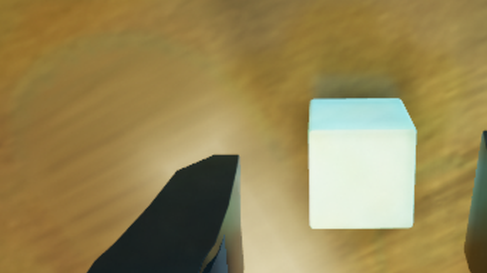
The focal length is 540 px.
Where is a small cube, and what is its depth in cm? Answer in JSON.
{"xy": [363, 152], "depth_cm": 11.4}
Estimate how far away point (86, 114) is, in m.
0.136
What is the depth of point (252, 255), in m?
0.146
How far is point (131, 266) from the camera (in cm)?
7.0
